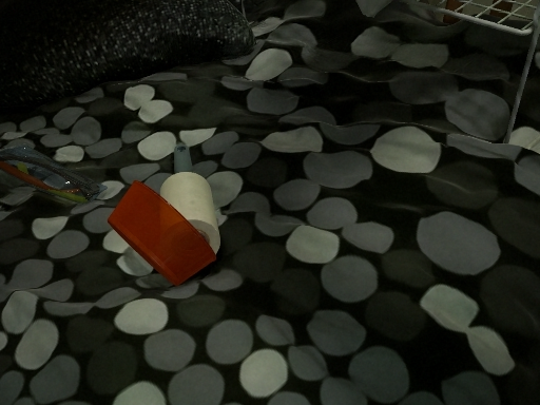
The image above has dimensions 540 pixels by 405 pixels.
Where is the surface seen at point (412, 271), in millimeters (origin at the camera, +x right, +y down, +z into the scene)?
(139, 67, 417)

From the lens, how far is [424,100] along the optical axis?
621 millimetres

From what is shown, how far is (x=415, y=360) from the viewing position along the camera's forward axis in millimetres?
388

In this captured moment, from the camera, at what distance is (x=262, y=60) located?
2.496 feet

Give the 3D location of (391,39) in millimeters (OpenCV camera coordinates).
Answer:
(218, -291, 764)

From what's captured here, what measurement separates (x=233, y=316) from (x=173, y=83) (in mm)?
457

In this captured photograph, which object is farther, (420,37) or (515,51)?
(420,37)

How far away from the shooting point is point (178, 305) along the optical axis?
398mm

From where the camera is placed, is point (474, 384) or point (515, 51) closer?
point (474, 384)

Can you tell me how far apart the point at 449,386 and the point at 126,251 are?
0.36 metres

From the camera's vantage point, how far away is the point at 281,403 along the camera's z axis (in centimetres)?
34.2

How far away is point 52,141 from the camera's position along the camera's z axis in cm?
65.6

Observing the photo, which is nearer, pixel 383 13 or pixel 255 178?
pixel 255 178

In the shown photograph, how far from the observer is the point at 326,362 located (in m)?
0.38

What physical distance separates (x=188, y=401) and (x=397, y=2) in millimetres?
843

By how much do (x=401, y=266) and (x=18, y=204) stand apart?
479 millimetres

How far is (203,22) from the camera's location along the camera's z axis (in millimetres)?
742
